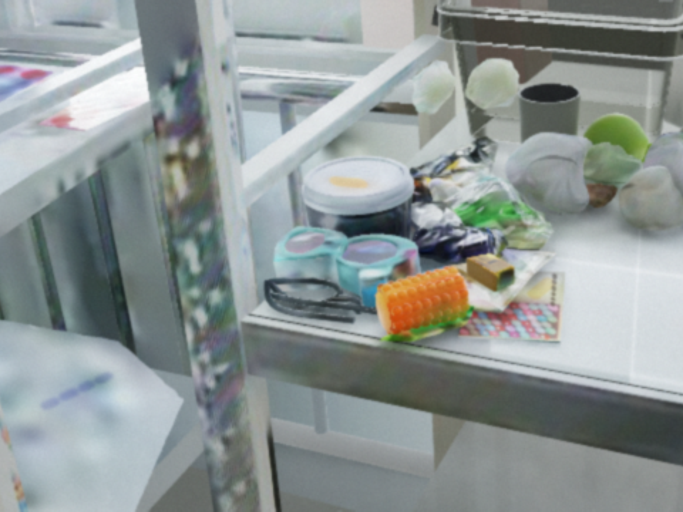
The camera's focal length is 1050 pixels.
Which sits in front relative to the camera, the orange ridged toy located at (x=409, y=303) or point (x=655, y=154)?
the orange ridged toy located at (x=409, y=303)
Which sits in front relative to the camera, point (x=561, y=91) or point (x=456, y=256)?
point (x=456, y=256)
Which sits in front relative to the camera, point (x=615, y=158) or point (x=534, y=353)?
point (x=534, y=353)
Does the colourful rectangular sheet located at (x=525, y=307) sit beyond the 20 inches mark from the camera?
yes
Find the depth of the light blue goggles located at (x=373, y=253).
32.2 inches
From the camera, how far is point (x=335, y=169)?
35.1 inches
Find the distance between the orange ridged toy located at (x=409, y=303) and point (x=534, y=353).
3.7 inches
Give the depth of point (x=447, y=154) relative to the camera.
40.5 inches
